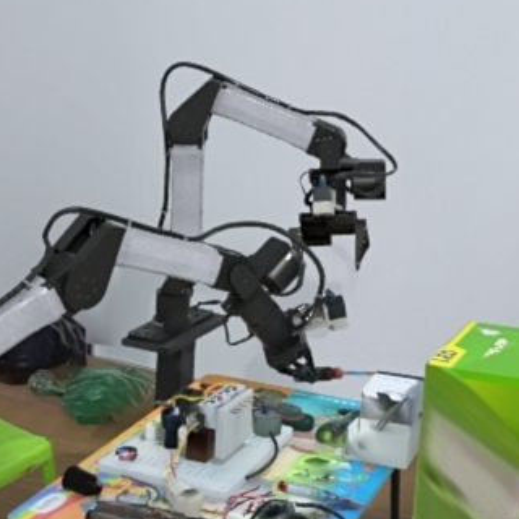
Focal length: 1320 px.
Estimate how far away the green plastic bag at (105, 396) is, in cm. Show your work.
Actual span ≈ 17.7 cm
Opposite edges: (63, 393), (147, 399)
Span in the image = √((147 − 63)² + (399 − 393)²) = 84 px
Distance from the camera = focal length × actual span ÷ span in the image = 1320 × 17.7 ÷ 84 = 278.1 cm
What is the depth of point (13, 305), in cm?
174.3
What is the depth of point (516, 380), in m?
1.788
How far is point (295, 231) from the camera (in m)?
2.240
